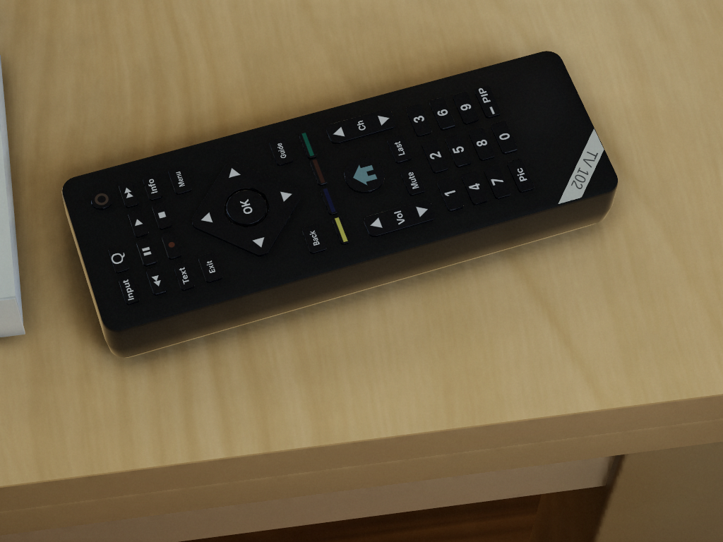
Q: Could you estimate how far point column 476, row 324 is from the camera, in centimeters?
A: 59.0 centimeters
Q: camera to point column 532, row 348 distance pls
(in centimeters)
A: 58.6 centimeters
Q: Range to point column 437, row 179, in centimeters?
A: 58.4 centimeters
Q: what is distance of point column 453, row 103 to the camera
(in centimeters)
A: 59.7 centimeters
Q: Depth estimate for point column 66, row 396, please. (in centimeters)
A: 57.5 centimeters
